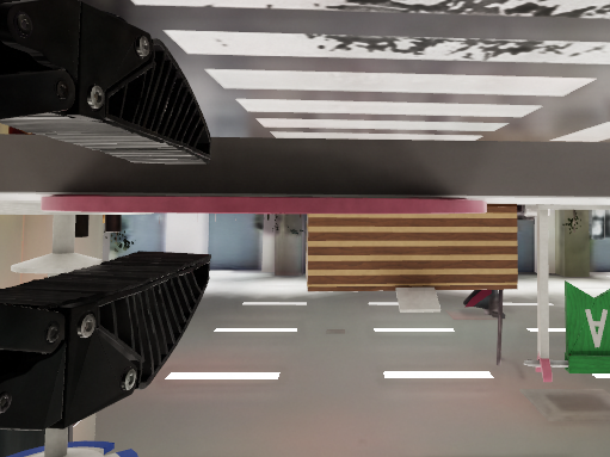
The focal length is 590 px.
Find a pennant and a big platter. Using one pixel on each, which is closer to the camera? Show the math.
Pennant: pixel (601, 332), depth: about 55.2 cm
Big platter: pixel (179, 201), depth: about 20.9 cm
Depths: 20.9 < 55.2
Answer: big platter
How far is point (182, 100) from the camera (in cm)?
17.2
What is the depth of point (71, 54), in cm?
12.2
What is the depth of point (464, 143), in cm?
25.3
